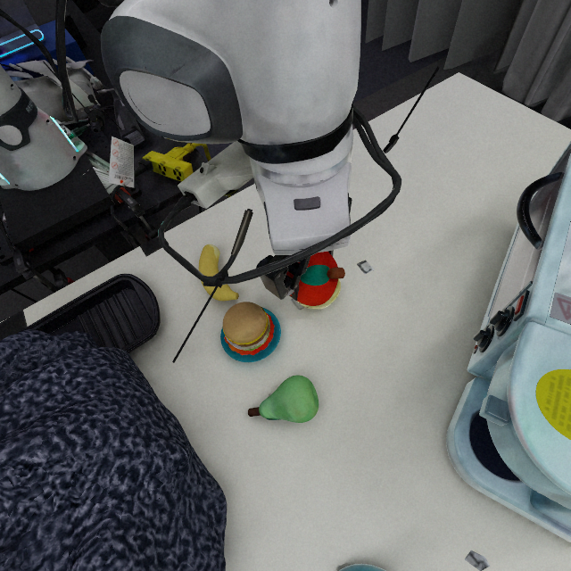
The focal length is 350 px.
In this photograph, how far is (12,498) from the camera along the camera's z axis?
31.6 centimetres

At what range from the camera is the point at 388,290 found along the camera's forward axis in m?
0.59

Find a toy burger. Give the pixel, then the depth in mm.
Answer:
(252, 320), 508 mm

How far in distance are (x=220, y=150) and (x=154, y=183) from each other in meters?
1.41

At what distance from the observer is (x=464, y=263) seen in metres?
0.60

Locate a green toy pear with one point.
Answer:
[288, 404]

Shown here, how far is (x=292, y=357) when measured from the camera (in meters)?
0.55

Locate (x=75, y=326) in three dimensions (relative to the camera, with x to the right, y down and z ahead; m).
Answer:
(-0.373, 0.072, 0.615)

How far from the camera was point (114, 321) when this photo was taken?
60.8cm

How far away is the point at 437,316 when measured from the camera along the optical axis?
1.822 ft

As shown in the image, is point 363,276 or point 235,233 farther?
point 235,233

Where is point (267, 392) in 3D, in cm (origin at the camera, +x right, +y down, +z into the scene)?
(-2.8, 16.1, 52.4)

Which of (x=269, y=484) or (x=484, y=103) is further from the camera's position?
(x=484, y=103)

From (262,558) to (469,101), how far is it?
0.98m

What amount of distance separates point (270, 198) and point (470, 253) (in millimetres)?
474

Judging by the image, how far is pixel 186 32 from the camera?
0.20 metres

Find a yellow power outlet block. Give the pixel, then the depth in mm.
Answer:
[172,166], 719 mm

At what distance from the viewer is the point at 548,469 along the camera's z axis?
0.27 meters

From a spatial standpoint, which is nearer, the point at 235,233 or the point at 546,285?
the point at 546,285

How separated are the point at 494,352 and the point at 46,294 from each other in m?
1.85
